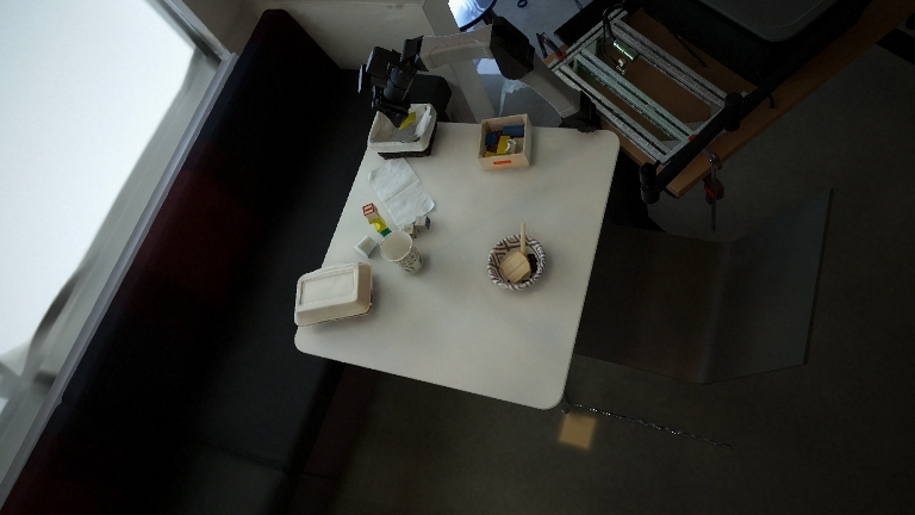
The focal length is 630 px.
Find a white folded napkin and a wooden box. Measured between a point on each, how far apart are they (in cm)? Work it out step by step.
White folded napkin: at (387, 182), depth: about 186.2 cm
Wooden box: at (500, 162), depth: about 171.9 cm
Gap across the image: about 32.7 cm
Depth gap = 186.2 - 171.9 = 14.3 cm
Straight-line distance = sqrt(gap across the image^2 + depth gap^2) = sqrt(32.7^2 + 14.3^2) = 35.7 cm
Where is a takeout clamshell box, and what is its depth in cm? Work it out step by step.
Location: (316, 290)
Edges: (295, 300), (372, 285)
Size in the image = sqrt((372 - 295)^2 + (300 - 285)^2) = 78 px
Physical size: about 21.7 cm
Depth = focal length * physical size / size in the image = 630 * 21.7 / 78 = 175.3 cm
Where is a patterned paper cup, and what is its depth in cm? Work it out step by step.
Location: (397, 253)
Edges: (389, 233), (410, 272)
Size in the image = sqrt((410 - 389)^2 + (272 - 233)^2) = 44 px
Physical size: about 12.3 cm
Depth = focal length * physical size / size in the image = 630 * 12.3 / 44 = 176.1 cm
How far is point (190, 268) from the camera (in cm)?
203.8
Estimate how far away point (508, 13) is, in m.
2.979
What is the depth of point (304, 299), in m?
1.694
